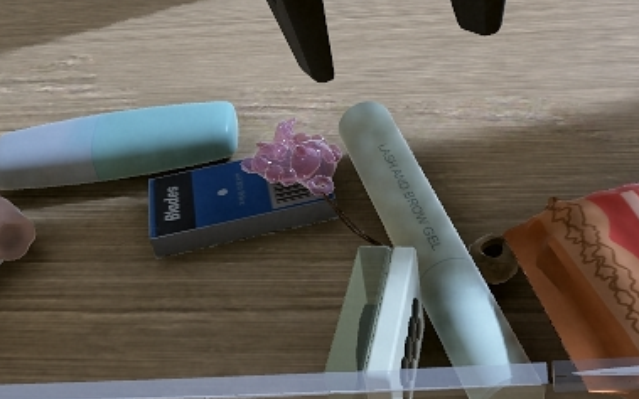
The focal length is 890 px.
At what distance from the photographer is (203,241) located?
240 mm

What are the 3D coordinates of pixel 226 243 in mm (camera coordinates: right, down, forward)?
(-25, 12, 241)

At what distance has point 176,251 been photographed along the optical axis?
0.789ft

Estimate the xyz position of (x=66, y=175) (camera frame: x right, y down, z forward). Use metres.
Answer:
(-0.075, -0.007, 0.267)

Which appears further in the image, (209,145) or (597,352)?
(209,145)

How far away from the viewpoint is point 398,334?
0.172 meters

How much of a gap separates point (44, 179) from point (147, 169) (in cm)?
3.1

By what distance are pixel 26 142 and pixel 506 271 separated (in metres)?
0.151

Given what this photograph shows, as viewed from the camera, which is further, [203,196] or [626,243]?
[203,196]

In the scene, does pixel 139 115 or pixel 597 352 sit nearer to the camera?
pixel 597 352

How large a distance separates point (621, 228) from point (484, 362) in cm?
4.0

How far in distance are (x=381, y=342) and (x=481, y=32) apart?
6.1 cm

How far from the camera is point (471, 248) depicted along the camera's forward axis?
21.4 cm

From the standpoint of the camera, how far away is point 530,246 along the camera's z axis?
19.2 centimetres

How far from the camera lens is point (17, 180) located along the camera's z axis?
269 mm

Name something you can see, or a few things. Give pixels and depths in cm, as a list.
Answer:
- rounded turquoise lavender block (187,133): 26.4 cm
- pale green tube (371,125): 24.8 cm
- small pale green box (373,339): 17.2 cm

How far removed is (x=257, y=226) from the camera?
9.45 inches

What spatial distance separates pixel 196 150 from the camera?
264 mm
